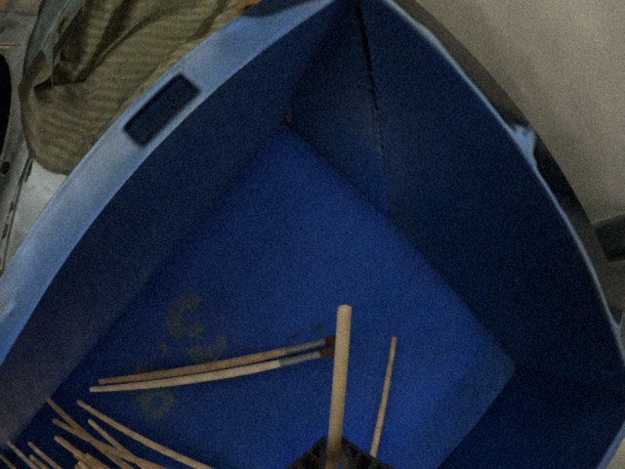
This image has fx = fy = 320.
[INFO] the spot at pixel (109, 63) distance to camera: 161 mm
[INFO] the spot at pixel (213, 248) vs the spot at pixel (477, 220) nearer: the spot at pixel (477, 220)
[INFO] distant one of the spot at pixel (123, 288), the spot at pixel (384, 286): the spot at pixel (384, 286)
[INFO] camera depth of the spot at pixel (528, 436): 169 mm
[INFO] est. distance the spot at pixel (384, 286) to the spot at pixel (109, 63): 235 mm
[INFO] camera-to-spot at pixel (62, 385) distance: 165 mm
